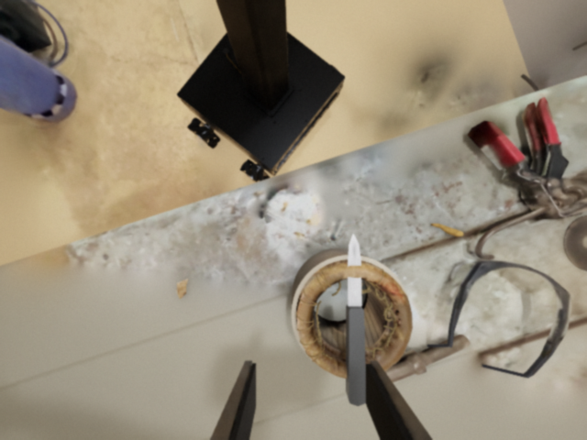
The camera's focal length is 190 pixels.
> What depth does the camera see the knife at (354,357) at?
0.202 m.
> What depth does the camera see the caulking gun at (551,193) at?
0.280 m.
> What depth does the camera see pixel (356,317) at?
0.204 m.
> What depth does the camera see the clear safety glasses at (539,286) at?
0.289 m.
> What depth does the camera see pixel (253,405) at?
0.101 m.
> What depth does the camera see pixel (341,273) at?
0.210 m.
